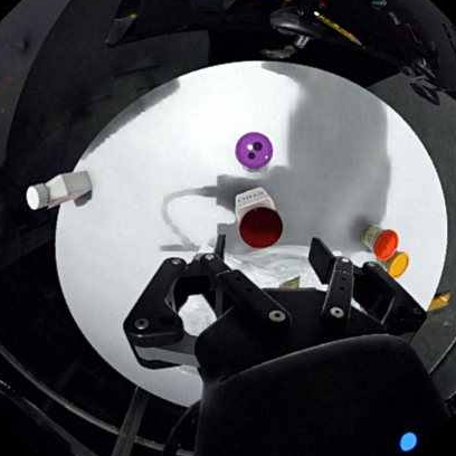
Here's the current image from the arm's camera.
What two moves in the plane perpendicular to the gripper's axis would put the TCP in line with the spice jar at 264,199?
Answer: right by 0.3cm, up by 2.3cm
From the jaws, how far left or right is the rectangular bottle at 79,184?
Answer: left by 27.2cm
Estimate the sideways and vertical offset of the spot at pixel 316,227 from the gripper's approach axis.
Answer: right by 10.3cm, down by 3.8cm
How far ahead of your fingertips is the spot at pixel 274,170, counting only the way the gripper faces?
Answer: ~13.9cm
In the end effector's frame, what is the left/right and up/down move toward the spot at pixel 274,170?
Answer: right by 2.8cm, up by 4.6cm
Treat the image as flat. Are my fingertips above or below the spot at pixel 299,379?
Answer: above
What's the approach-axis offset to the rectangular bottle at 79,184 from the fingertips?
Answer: ~10.8cm
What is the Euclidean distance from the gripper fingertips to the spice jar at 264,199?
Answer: ~6.0cm
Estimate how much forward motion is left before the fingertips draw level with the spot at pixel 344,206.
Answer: ~13.6cm
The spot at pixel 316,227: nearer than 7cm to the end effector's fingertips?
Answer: no
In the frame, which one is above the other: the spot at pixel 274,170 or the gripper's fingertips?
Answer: the spot at pixel 274,170
